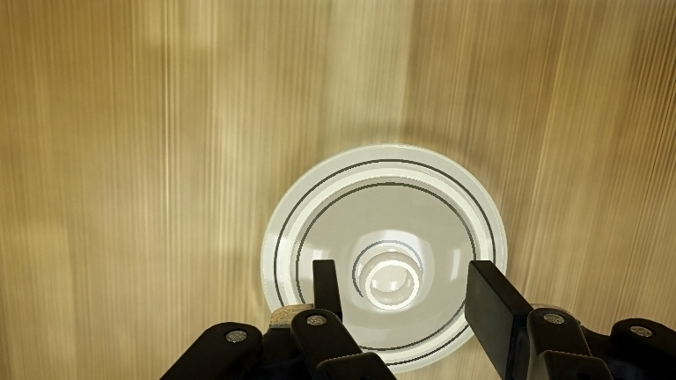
wrist cam up-down from the gripper axis to the surface at <613, 121>: up: 5.0 cm
the surface at <574, 54> forward distance from tips along the tool axis: 2.6 cm
the surface at <21, 214> separation from fingertips: 13.8 cm
planar fingertip move to the surface at <574, 54>: right: 6.5 cm, up: 7.4 cm
